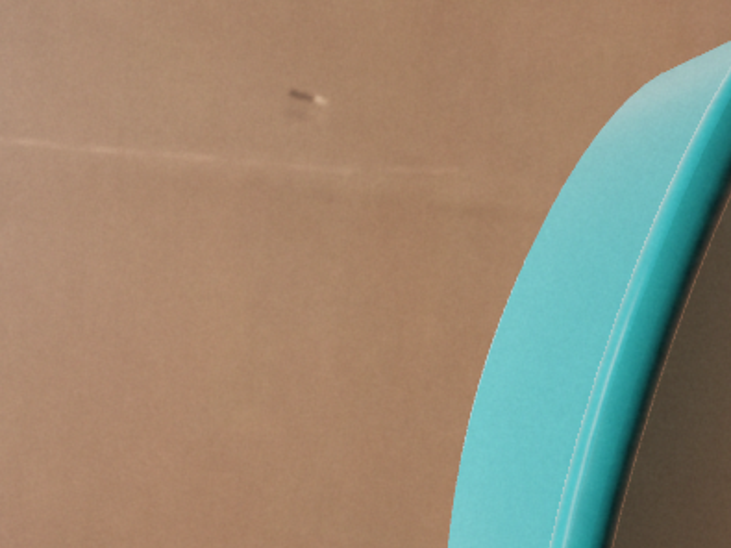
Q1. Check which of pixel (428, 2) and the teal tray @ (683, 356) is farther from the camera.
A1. Pixel (428, 2)

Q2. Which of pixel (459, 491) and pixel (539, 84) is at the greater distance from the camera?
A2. Pixel (539, 84)

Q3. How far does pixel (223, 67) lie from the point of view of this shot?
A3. 60.9 centimeters

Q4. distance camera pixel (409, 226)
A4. 63.5 centimeters

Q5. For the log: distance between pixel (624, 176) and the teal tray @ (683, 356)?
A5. 4.4 centimeters

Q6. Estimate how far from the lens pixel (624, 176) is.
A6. 8.6 centimeters

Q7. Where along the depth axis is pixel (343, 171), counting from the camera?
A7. 62.6 centimeters

